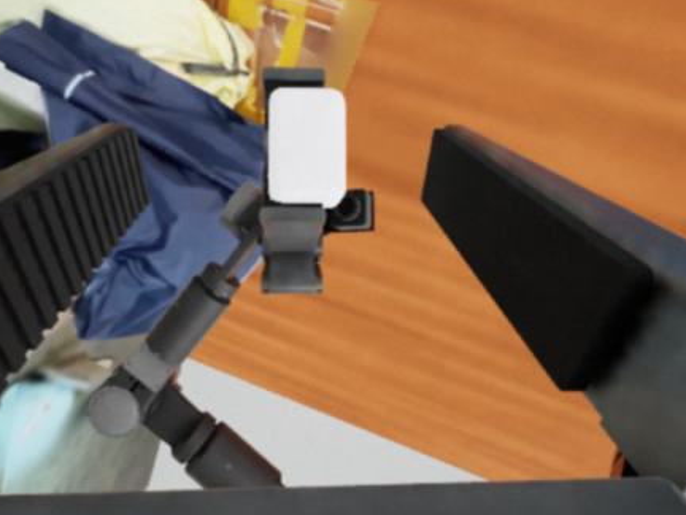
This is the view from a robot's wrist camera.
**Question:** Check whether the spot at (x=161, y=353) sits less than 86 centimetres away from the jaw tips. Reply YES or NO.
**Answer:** YES

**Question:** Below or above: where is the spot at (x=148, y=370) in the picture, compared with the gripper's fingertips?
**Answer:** below

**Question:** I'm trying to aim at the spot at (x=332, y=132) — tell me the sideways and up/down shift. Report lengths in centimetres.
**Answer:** 1.5 right and 0.1 up

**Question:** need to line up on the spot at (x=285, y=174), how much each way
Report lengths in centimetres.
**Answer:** 0.1 left and 1.0 down

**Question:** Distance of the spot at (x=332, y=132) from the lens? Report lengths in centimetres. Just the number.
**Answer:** 12.3

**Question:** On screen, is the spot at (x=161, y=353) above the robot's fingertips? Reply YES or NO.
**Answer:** NO

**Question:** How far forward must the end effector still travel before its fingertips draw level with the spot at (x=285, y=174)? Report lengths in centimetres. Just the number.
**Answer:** 0.8

